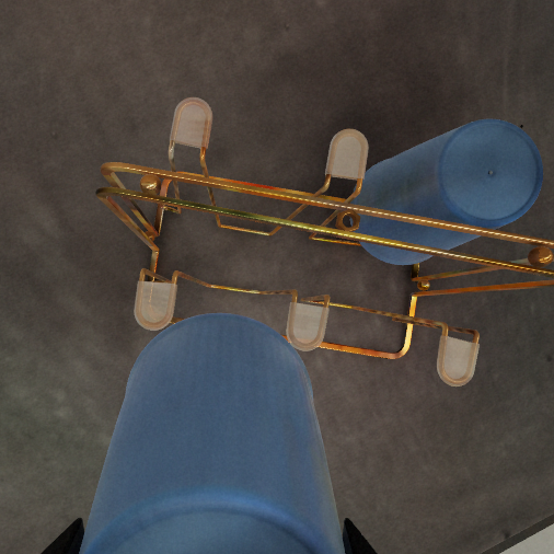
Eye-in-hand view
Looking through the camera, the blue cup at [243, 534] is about 0.08 meters away.
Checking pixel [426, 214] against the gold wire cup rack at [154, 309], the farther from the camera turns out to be pixel [426, 214].
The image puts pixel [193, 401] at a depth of 0.10 meters.
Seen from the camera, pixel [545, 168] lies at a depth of 0.40 meters.
